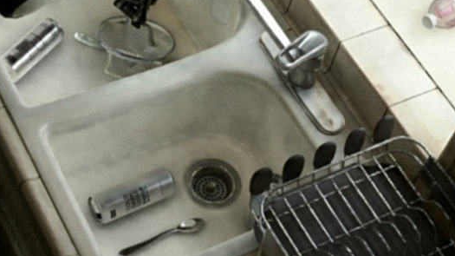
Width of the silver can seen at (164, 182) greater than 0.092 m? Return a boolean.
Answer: False
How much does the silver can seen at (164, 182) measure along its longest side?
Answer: Judging from the image, the silver can seen at (164, 182) is about 0.16 m long.
